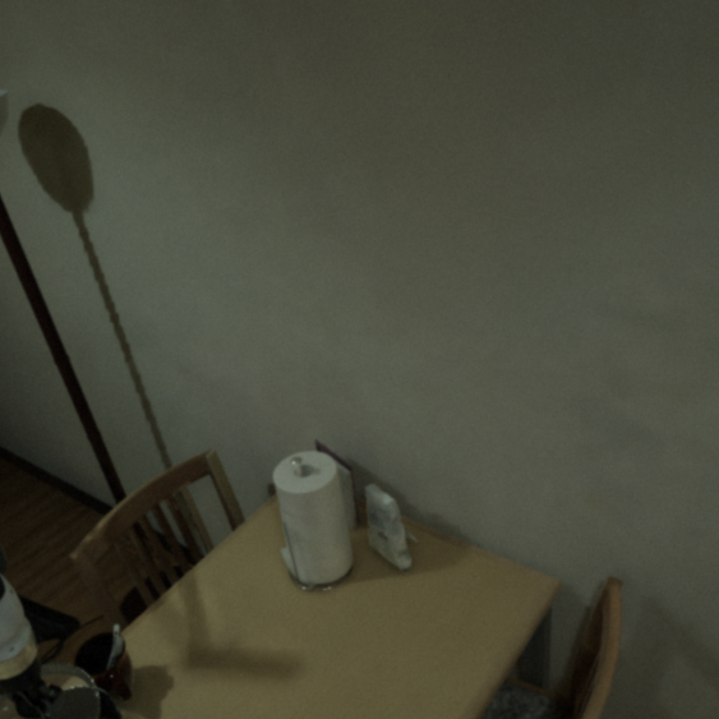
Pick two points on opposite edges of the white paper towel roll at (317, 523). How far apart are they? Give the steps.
Actual size ~ 30.8 cm
Endpoints: (300, 452), (332, 582)
Size in pixels = sqrt((332 - 300)**2 + (582 - 452)**2) = 134 px
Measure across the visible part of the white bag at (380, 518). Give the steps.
Actual size ~ 20.8 cm
Endpoints: (365, 491), (408, 568)
Size in pixels = sqrt((408 - 365)**2 + (568 - 491)**2) = 88 px
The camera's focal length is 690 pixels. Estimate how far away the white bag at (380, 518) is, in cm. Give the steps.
Distance from the camera = focal length * actual size / size in pixels = 690 * 20.8 / 88 = 163.1 cm
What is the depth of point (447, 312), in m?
1.315
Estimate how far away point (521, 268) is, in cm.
116.9
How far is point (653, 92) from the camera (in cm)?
91.1
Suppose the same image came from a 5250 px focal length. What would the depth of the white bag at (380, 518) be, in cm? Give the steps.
Distance from the camera = focal length * actual size / size in pixels = 5250 * 20.8 / 88 = 1240.9 cm
